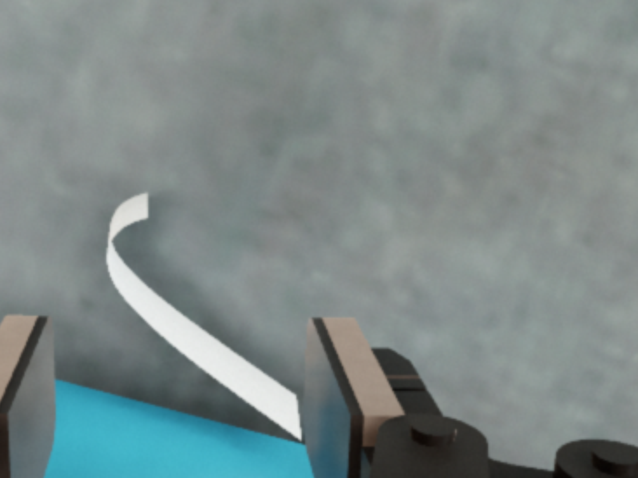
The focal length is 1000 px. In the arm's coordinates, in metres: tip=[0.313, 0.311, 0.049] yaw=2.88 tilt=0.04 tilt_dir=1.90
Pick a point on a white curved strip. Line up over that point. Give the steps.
White curved strip: pixel (210, 351)
Spot straight below the gripper: (172, 236)
Offset right in the image: about 0.009 m
Offset up in the image: about -0.025 m
Image right, in the arm's axes = (cos(yaw), sin(yaw)) = (cos(2.88), sin(2.88)) = (-0.966, 0.259)
Image up, in the arm's axes = (-sin(yaw), cos(yaw)) = (-0.259, -0.966)
Move = offset right * image right + offset up * image up = 0.009 * (-0.966, 0.259) + (-0.025) * (-0.259, -0.966) = (-0.002, 0.026) m
New position = tip + move = (0.313, 0.311) + (-0.002, 0.026) = (0.311, 0.337) m
Distance to move = sqrt((-0.002)^2 + 0.026^2) = 0.026 m
Lined up to begin with (within 0.02 m)? 0.026 >= 0.02, so no
